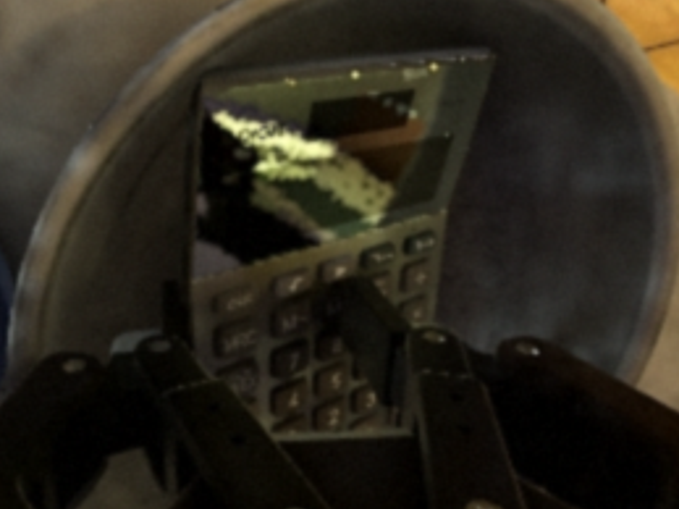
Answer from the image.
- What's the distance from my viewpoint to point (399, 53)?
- 15.0 cm
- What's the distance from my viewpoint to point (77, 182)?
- 10.2 cm
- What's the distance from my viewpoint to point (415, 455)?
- 10.0 cm
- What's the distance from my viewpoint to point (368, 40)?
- 17.1 cm
